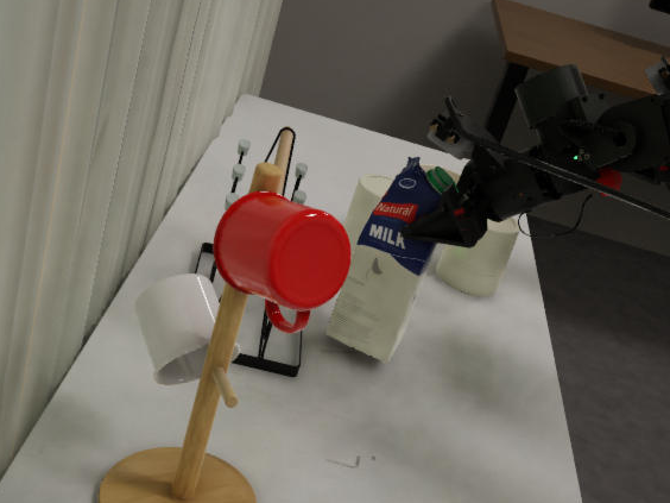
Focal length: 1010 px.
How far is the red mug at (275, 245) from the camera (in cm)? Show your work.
True size ≈ 9.5 cm
Edges: (231, 205), (332, 297)
Apparent size = √((332 − 231)² + (297 − 205)²) = 137 px
Distance from the camera = focal length × true size / apparent size = 1010 × 9.5 / 137 = 70.0 cm
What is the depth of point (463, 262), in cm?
131.0
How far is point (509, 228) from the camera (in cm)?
130.2
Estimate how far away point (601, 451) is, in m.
2.465
